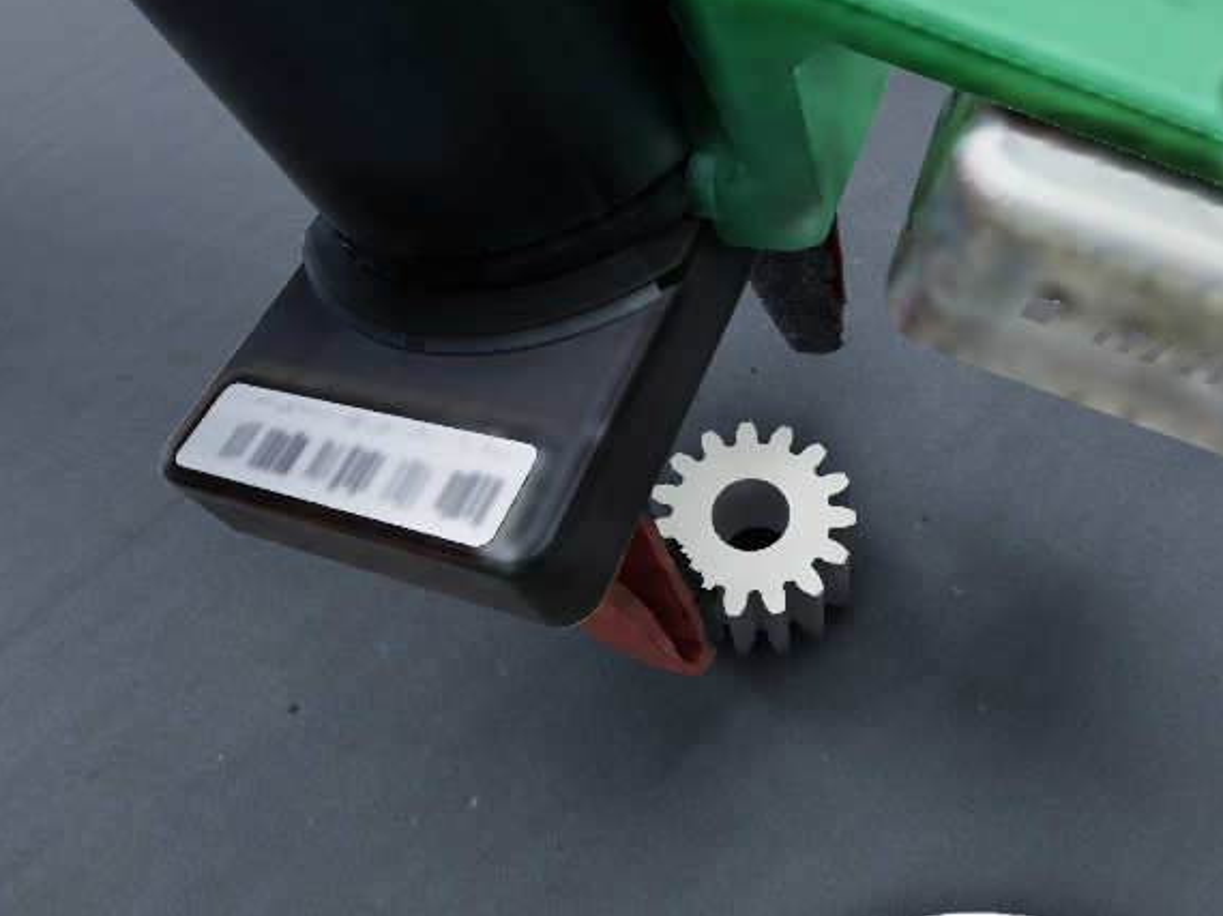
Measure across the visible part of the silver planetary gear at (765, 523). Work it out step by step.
Actual span ≈ 4.4 cm
Endpoints: (709, 431), (823, 618)
Span in pixels = √((823 − 709)² + (618 − 431)²) = 219 px
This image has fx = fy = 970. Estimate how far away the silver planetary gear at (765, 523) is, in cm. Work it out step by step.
Distance from the camera = focal length × actual span / span in pixels = 970 × 4.4 / 219 = 19.5 cm
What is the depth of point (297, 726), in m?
0.205
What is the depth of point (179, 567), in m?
0.227
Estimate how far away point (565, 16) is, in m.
0.077
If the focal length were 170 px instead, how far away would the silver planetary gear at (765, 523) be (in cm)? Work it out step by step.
Distance from the camera = focal length × actual span / span in pixels = 170 × 4.4 / 219 = 3.4 cm
